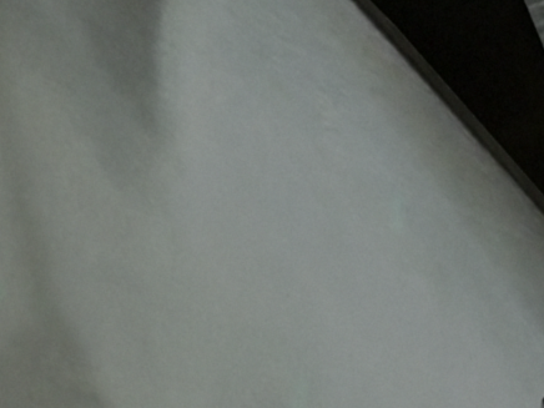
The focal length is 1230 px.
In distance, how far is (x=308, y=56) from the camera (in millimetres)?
352

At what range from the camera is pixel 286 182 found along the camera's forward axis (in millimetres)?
308

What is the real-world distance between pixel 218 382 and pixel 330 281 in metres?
0.062

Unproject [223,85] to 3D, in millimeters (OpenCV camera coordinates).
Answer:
(-12, -29, 305)

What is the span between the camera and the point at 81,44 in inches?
10.37

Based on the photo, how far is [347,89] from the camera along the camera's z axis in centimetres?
36.3

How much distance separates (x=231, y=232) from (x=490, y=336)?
0.121m

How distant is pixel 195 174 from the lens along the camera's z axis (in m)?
0.276

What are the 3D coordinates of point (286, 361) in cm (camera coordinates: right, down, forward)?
(0.3, 3.5, 27.1)

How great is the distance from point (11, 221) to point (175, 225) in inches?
1.86

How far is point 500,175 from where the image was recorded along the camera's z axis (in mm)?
438

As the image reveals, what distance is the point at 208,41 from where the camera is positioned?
0.309m

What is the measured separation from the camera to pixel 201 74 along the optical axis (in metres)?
0.298

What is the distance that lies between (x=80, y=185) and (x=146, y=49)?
0.053m

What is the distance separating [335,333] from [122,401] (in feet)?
0.269

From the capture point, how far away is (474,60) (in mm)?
407

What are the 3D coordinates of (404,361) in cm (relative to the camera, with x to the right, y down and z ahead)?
(3.4, 4.0, 31.6)
